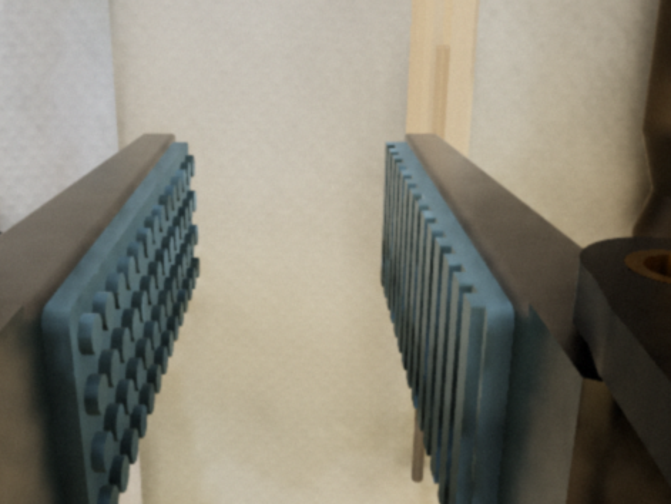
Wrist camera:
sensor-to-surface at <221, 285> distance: 20.6cm
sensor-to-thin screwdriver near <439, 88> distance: 17.6cm
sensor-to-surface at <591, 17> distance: 18.7cm
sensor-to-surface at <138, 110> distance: 18.9cm
